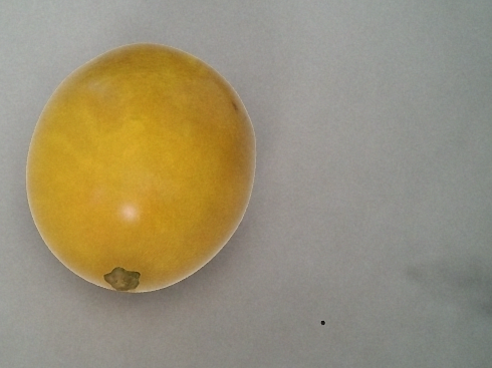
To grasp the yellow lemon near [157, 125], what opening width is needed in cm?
5.5 cm.
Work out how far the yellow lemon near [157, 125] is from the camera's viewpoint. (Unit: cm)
23.3 cm.
